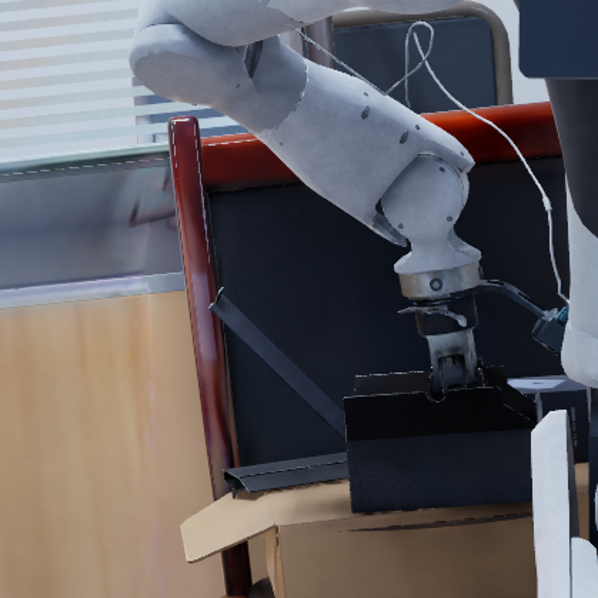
What is the depth value of the black box at 450,458?

3.25 meters.

How far does the camera sit from the surface at 173,173?

3.51 meters.

I'd like the distance from the camera to the surface at 471,347.

3.28 meters.

Is distance camera to the surface at 391,231 smaller than 2 meters?

No.

What's the depth of the surface at 341,283 in this frame?

3.53 meters.

Is the separation between the surface at 490,341 and the camera under 4.9 meters?

Yes.

